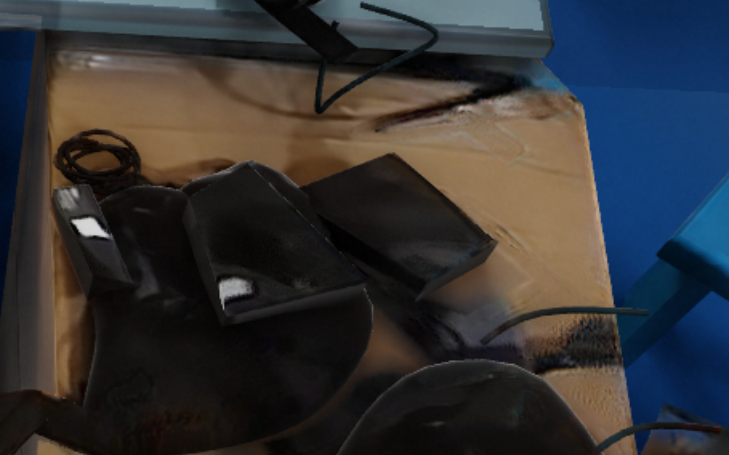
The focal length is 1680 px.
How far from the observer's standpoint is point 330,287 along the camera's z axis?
3.493ft

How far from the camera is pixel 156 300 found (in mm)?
1060

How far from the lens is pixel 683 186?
2.114 m

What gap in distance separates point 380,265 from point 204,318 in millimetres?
137

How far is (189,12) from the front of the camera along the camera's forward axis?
1.169 meters

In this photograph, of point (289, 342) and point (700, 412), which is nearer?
point (289, 342)

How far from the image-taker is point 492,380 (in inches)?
43.17

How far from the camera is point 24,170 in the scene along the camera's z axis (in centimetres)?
137.4

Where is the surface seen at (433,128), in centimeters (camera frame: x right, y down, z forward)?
(5.0, -7.2, 122.0)

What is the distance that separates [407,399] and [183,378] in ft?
0.481

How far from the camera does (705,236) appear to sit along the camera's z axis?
152.8 centimetres

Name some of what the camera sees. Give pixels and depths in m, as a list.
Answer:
- flat black case (385,244): 1.128 m

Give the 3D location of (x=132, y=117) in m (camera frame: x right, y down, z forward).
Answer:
(-0.160, -0.076, 1.163)

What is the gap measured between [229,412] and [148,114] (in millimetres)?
233

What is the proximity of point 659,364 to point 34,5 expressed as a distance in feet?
3.518

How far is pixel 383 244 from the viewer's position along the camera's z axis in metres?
1.127
